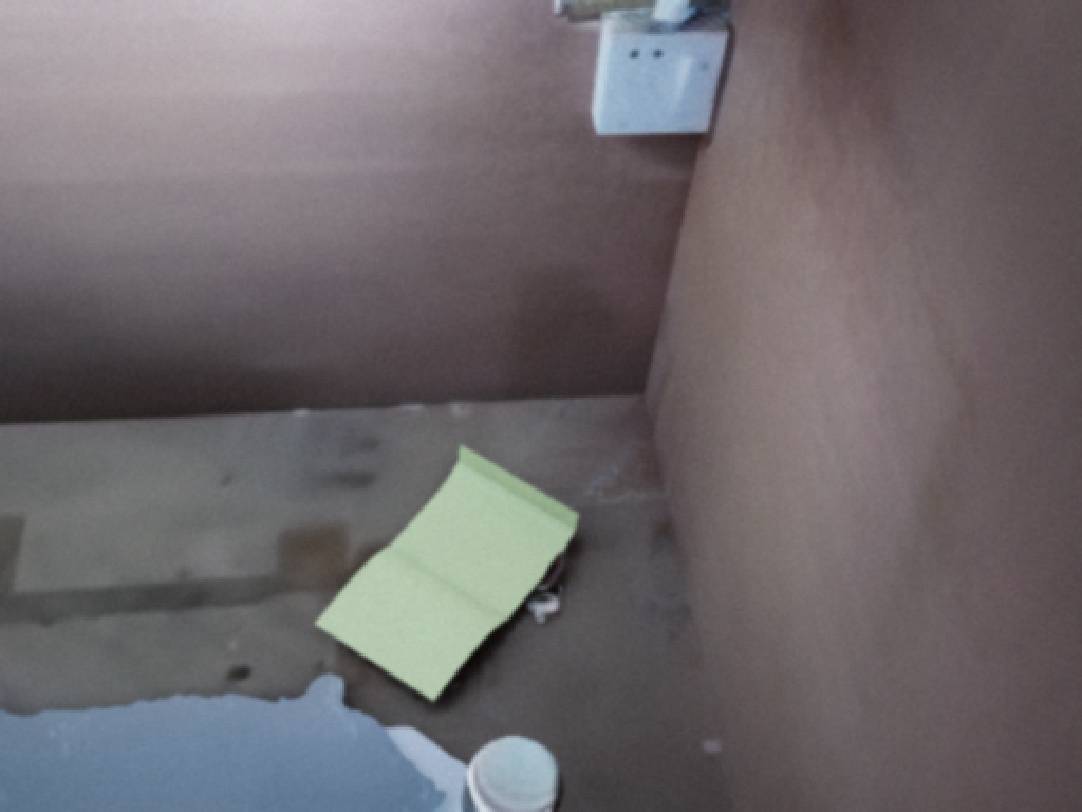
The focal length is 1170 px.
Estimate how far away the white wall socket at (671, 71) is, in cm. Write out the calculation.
True span ≈ 9.0 cm
Opposite edges: (595, 71), (720, 71)
Span in pixels = 720 − 595 = 125 px
Distance = focal length × true span / span in pixels = 1170 × 9.0 / 125 = 84.2 cm
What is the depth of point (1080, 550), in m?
0.430
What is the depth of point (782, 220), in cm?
73.8
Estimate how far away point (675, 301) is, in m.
1.023
